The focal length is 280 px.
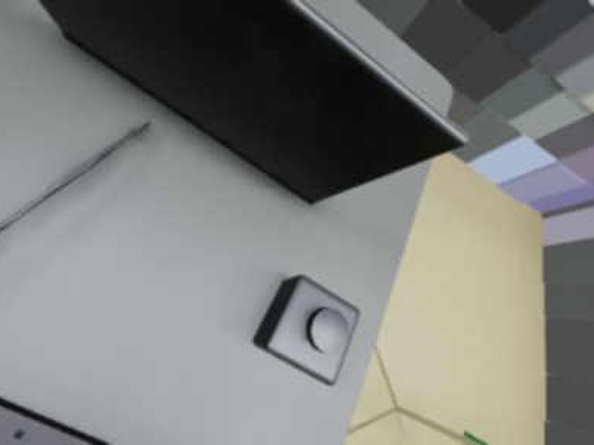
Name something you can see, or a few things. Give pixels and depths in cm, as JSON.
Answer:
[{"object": "laptop", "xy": [293, 81], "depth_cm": 16.5}]

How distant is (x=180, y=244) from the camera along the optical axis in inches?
11.72

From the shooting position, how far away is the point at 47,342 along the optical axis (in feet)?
0.772

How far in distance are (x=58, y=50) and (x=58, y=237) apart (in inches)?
8.31

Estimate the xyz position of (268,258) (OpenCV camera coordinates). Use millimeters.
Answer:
(-34, 43, 331)

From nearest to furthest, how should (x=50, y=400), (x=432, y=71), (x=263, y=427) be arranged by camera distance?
(x=50, y=400), (x=263, y=427), (x=432, y=71)

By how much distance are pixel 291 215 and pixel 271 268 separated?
7.3 cm

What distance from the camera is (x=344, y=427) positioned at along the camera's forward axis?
0.312 metres

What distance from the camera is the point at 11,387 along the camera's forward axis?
0.220m

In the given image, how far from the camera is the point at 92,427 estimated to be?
0.232 metres

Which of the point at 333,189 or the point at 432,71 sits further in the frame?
the point at 432,71

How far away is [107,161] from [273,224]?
19.0cm

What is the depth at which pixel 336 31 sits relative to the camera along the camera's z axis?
124mm

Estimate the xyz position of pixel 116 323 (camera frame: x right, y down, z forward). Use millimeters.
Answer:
(-167, 94, 258)

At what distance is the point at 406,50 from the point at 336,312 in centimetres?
54.3

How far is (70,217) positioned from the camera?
26.6 cm

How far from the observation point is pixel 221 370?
0.281 metres

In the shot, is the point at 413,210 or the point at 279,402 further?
the point at 413,210
